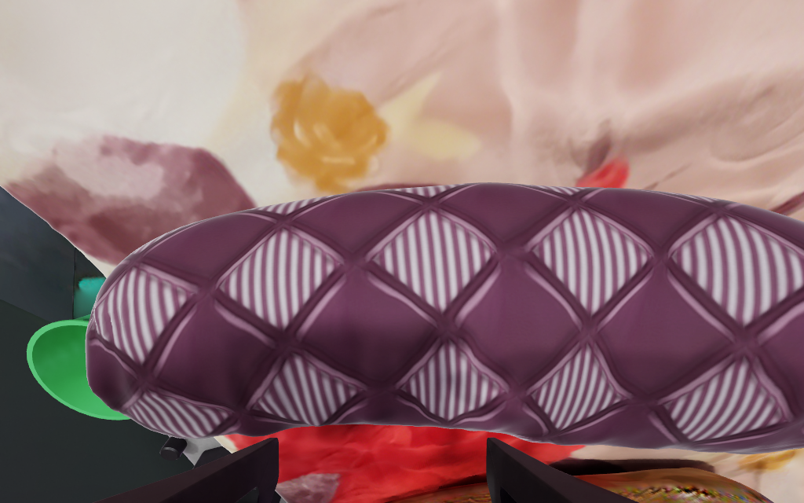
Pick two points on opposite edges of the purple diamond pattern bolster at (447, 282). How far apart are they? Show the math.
Actual size ≈ 15.5 cm
Edges: (443, 428), (450, 184)
Size in pixels = sqrt((450 - 443)^2 + (428 - 184)^2) = 244 px
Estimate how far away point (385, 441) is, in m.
0.362
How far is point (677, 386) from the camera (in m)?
0.167
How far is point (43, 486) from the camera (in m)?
1.050
